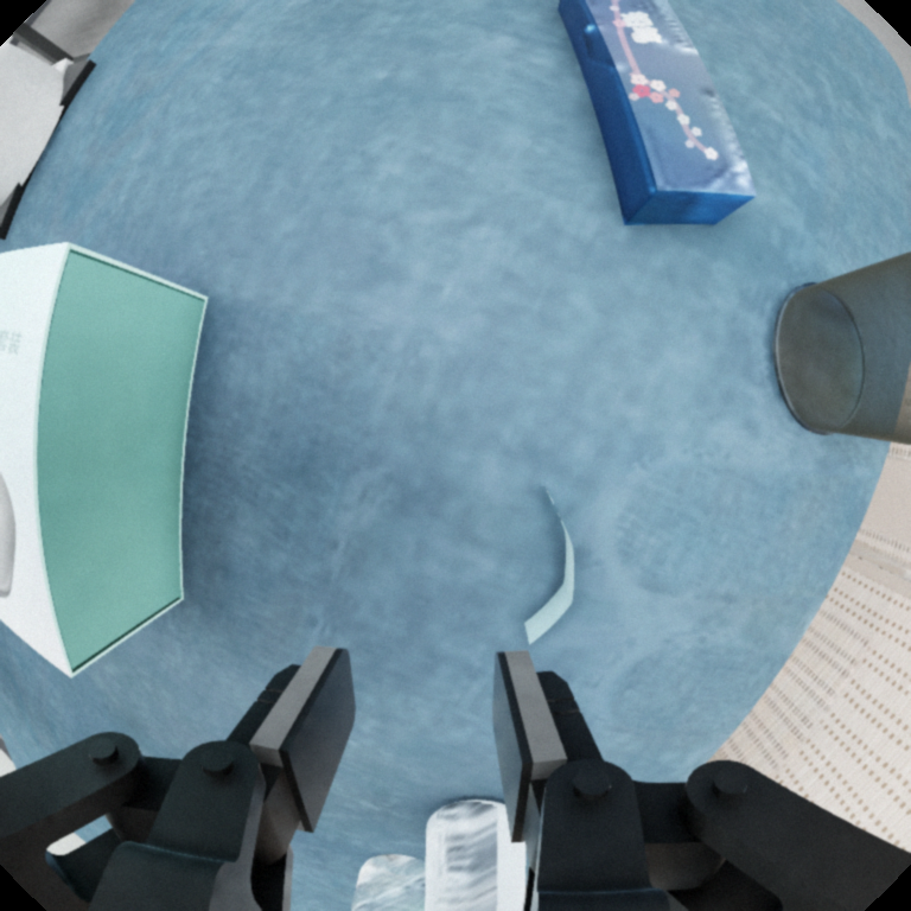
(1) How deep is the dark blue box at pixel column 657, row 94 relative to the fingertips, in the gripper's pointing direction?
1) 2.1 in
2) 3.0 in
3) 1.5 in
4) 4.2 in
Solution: 1
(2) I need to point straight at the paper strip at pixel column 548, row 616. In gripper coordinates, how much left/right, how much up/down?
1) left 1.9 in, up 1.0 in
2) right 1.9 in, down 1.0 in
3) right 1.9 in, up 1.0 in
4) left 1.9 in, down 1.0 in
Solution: 2
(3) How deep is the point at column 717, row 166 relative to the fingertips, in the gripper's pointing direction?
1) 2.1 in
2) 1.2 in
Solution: 1
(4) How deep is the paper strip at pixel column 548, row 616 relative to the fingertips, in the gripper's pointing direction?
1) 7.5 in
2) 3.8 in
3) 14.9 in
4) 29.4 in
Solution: 2
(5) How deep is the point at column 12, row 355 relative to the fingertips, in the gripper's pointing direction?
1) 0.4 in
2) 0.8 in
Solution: 1
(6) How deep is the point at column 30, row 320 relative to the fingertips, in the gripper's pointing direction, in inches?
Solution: 0.4 in
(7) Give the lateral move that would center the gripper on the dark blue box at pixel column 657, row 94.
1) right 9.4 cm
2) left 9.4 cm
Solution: 1
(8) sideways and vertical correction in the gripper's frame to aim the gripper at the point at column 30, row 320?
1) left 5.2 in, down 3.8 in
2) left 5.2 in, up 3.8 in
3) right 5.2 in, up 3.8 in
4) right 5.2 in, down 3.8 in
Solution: 2
